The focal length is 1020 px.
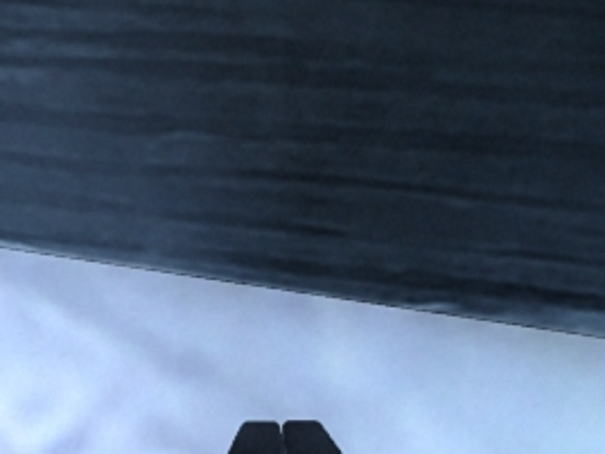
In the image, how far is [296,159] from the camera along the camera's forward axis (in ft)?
0.385

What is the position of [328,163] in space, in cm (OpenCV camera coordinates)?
(0.3, -0.7, 11.6)

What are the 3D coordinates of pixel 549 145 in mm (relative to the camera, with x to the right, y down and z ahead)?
(26, -9, 109)

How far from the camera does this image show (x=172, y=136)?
0.120 m

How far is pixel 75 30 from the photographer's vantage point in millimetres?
118

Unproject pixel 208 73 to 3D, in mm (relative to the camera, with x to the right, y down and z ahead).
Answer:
(-11, -18, 116)

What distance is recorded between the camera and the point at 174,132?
12.0cm

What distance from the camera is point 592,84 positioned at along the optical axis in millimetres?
105

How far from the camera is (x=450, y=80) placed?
109 mm

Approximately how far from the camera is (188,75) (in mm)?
117

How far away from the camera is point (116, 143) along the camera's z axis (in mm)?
123

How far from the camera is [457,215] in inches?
4.52
